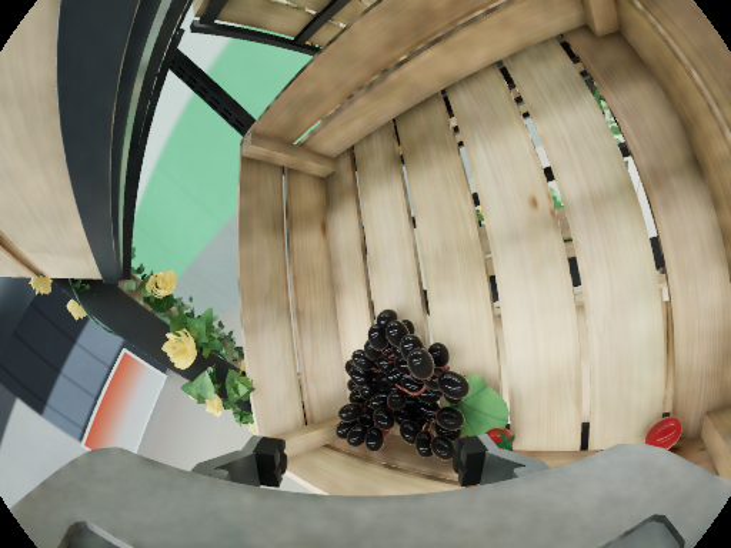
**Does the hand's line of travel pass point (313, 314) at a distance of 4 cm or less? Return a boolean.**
false

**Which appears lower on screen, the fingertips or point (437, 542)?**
In the photo, point (437, 542) appears lower than the fingertips.

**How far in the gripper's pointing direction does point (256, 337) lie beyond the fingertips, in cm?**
18 cm more.

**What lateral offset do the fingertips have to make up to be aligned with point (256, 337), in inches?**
It comes to 5 in left.

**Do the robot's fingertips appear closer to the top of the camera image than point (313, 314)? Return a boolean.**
False.

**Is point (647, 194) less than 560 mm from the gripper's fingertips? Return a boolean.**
true

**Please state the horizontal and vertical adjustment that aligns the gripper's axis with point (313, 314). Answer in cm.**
You'd move 7 cm left and 4 cm up.

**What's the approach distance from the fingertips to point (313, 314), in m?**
Around 0.24 m forward.

